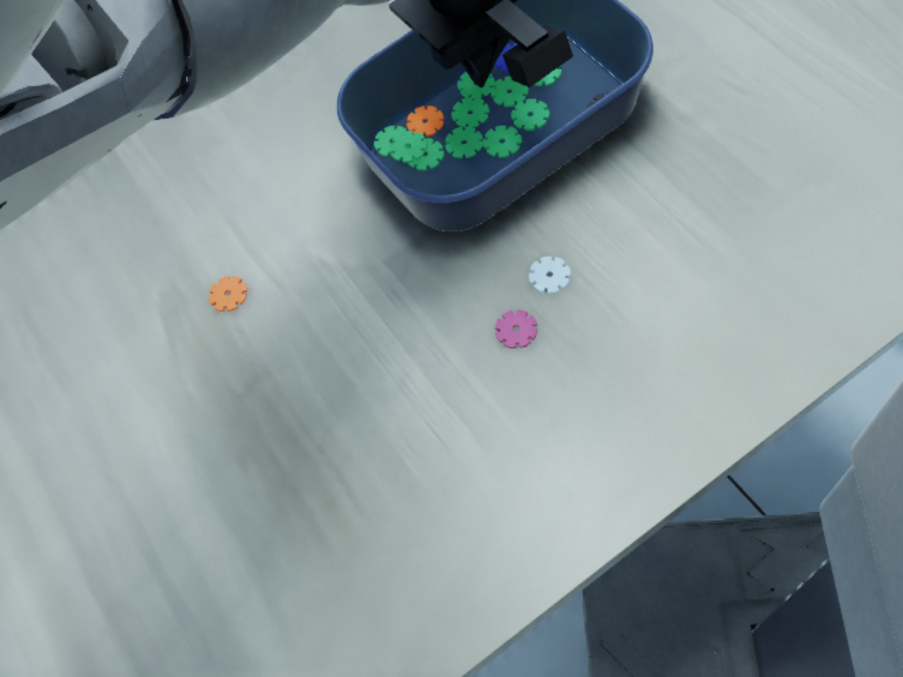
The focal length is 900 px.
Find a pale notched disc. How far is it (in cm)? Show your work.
Position in the image: (556, 272)
Endpoints: (529, 275), (571, 275)
Span in pixels = 571 − 529 = 42 px
True span ≈ 3.3 cm
Depth = focal length × true span / span in pixels = 900 × 3.3 / 42 = 70.7 cm
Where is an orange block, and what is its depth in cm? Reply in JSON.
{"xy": [232, 287], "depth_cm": 74.7}
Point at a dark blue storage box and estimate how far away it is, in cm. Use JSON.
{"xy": [404, 71], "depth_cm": 77.6}
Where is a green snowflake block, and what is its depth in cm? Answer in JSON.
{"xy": [532, 107], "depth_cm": 78.3}
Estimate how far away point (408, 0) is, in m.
0.708
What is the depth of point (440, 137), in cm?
78.6
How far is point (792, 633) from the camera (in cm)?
84.7
